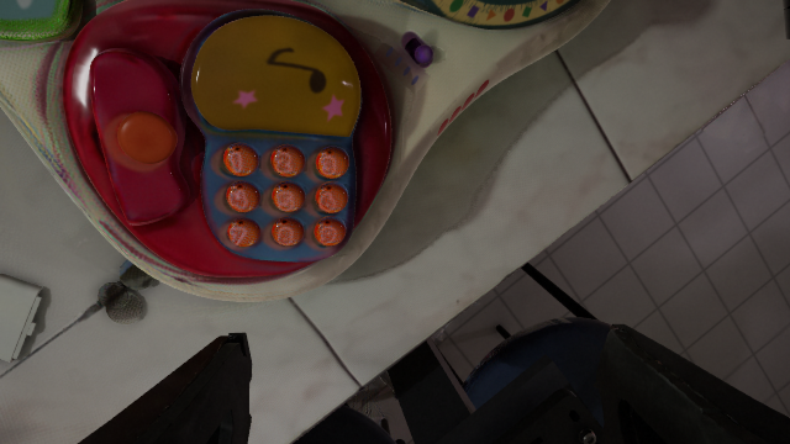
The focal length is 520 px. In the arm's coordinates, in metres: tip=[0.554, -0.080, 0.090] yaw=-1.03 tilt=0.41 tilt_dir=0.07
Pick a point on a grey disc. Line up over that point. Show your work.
Grey disc: pixel (115, 300)
Where the gripper would land: (342, 210)
Offset right in the image: about -0.142 m
Offset up in the image: about -0.064 m
Image right, in the arm's axes = (cos(yaw), sin(yaw)) = (cos(-1.03), sin(-1.03)) = (0.515, -0.857)
Image up, in the arm's axes = (-sin(yaw), cos(yaw)) = (0.857, 0.515)
Move = offset right * image right + offset up * image up = -0.142 * (0.515, -0.857) + (-0.064) * (0.857, 0.515) = (-0.128, 0.089) m
Target = tip + move = (0.554, -0.080) + (-0.128, 0.089) = (0.426, 0.009) m
Length of the move = sqrt((-0.128)^2 + 0.089^2) = 0.156 m
Lined up already (within 0.02 m)? 0.156 >= 0.02, so no
